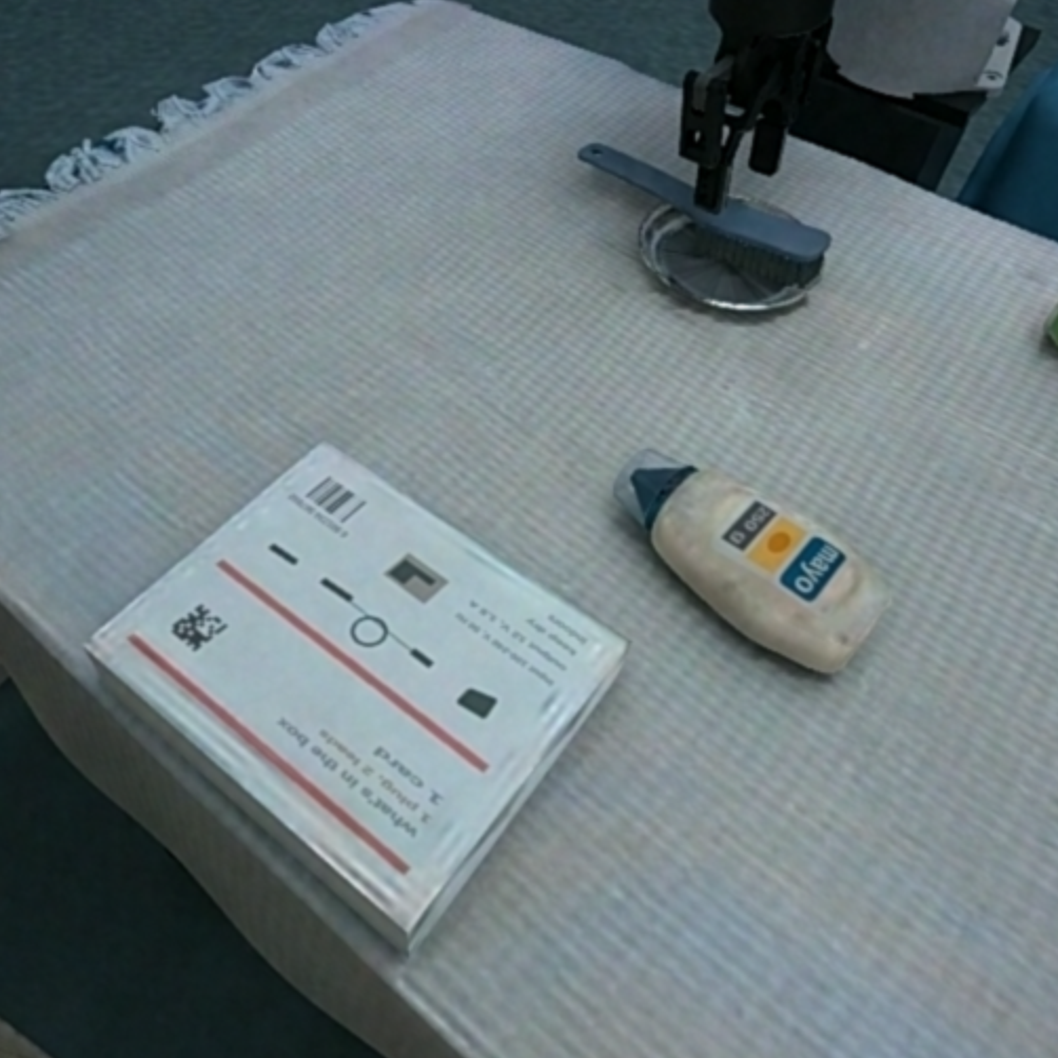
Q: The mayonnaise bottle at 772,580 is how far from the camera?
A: Roughly 47.6 cm.
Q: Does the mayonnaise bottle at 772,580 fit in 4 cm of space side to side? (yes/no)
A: No
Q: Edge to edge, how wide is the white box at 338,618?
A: About 20.2 cm.
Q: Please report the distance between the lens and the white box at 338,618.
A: 45.3 cm from the camera.
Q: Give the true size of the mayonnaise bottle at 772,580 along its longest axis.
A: Maybe 11.7 cm.
